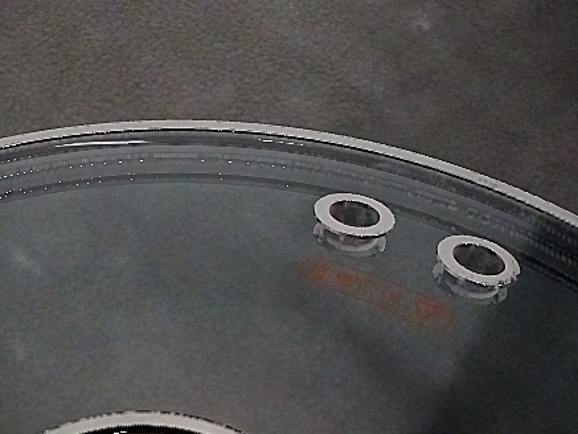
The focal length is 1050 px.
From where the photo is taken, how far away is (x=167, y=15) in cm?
40.3

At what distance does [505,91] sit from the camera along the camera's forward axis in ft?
1.261

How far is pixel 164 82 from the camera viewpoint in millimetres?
379

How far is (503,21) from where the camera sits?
1.343 feet

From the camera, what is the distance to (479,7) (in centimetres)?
41.4

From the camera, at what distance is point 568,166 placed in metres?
0.362

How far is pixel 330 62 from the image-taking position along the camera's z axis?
390mm

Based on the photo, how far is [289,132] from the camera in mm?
206
